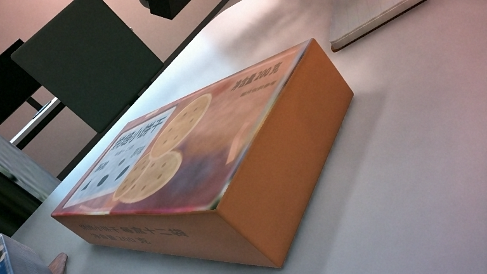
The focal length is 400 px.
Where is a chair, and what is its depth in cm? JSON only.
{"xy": [87, 80], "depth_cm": 165.5}
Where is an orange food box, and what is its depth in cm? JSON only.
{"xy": [273, 116], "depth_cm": 15.7}
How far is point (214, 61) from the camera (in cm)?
45.3
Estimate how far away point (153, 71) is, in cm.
180.6
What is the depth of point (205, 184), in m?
0.149
